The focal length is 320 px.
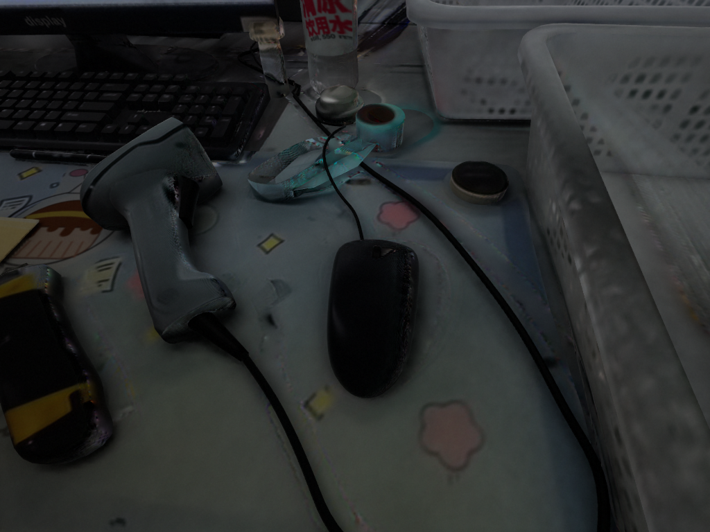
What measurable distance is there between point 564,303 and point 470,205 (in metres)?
0.11

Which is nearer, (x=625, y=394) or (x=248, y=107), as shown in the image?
(x=625, y=394)

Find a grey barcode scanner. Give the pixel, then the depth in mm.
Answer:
(160, 162), 244 mm

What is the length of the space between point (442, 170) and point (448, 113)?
0.322 feet

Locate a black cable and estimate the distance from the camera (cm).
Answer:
(591,457), 15.6 cm

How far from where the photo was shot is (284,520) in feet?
0.52

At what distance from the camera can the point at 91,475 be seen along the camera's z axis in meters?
0.17

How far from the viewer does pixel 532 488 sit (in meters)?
0.16

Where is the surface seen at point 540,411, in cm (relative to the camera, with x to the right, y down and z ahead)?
(10.7, 8.4, 18.5)

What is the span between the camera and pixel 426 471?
0.17m

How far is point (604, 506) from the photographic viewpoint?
147 mm

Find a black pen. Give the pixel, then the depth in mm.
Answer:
(79, 158), 325 mm

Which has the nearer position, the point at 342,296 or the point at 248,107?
the point at 342,296

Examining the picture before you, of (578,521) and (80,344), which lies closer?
(578,521)

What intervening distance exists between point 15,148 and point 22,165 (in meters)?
0.03

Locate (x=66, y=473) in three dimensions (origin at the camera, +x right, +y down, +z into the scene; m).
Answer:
(-0.154, 0.111, 0.171)

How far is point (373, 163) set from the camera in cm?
32.5

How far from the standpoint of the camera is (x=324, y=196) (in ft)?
0.97

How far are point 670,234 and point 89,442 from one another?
1.384 feet

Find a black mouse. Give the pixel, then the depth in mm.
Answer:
(377, 301), 191 mm

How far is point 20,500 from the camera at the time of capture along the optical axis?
16.4 cm
